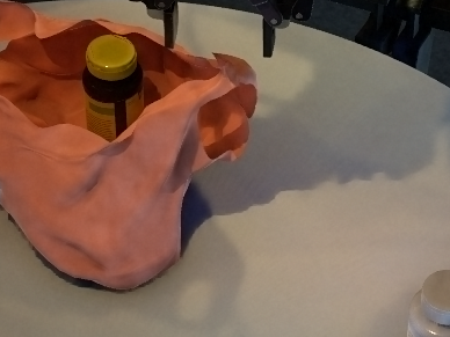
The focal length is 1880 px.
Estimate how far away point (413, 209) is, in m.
1.565
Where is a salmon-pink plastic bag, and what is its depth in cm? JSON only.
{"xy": [118, 218], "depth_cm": 146.0}
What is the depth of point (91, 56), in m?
1.514
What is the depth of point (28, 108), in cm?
159.0
